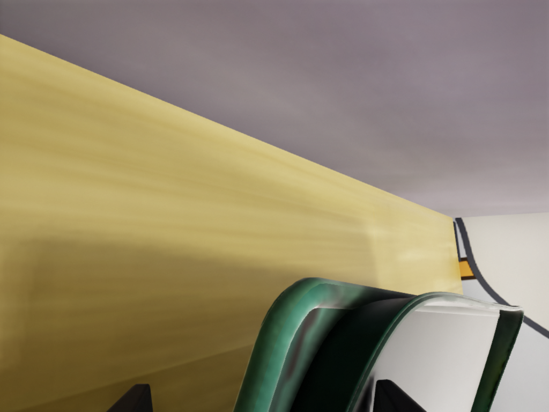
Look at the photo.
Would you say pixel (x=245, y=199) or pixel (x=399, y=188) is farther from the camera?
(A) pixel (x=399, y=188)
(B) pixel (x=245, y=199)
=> (A)
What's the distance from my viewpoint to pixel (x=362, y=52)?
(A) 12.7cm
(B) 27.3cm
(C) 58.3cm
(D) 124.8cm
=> (A)
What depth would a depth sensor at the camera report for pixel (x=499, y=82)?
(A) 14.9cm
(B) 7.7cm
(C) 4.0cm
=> (A)
